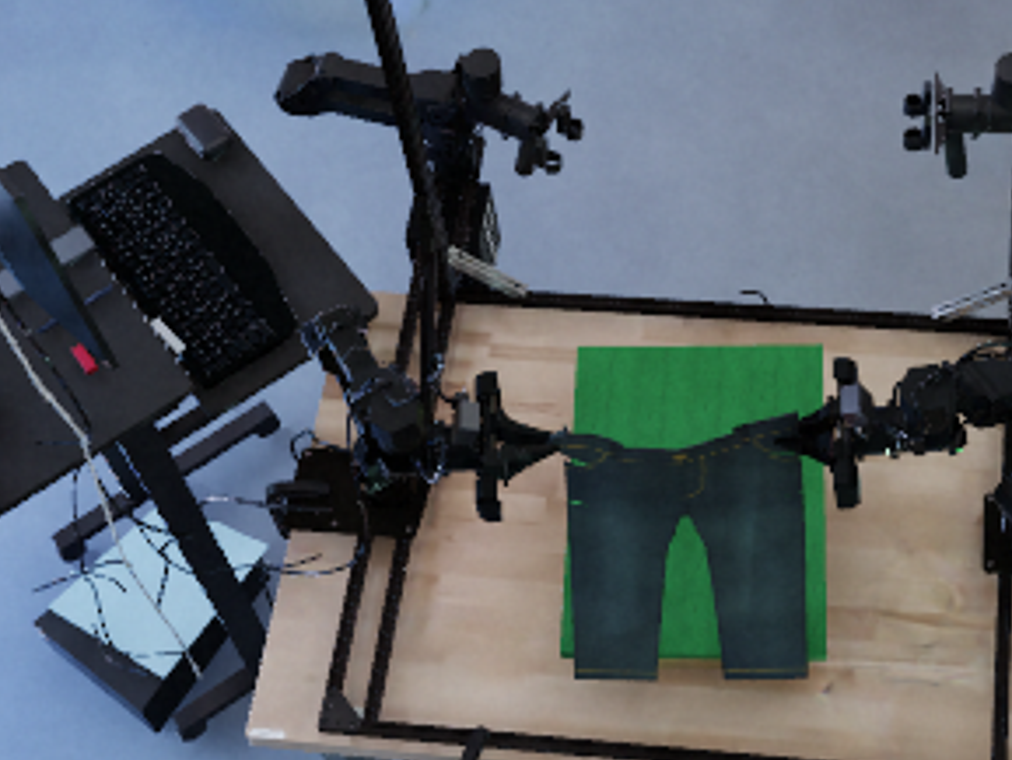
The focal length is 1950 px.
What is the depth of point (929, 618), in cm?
272.7
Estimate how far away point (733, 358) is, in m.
2.845
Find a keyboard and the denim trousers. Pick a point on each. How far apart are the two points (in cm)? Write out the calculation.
Keyboard: pixel (162, 267), depth ≈ 305.4 cm
Denim trousers: pixel (604, 541), depth ≈ 249.0 cm
Gap in the image plane ≈ 79.6 cm
Depth gap = 305.4 − 249.0 = 56.4 cm
Distance = √(gap in the image plane² + depth gap²) = √(79.6² + 56.4²) = 97.6 cm
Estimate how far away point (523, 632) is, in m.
2.778
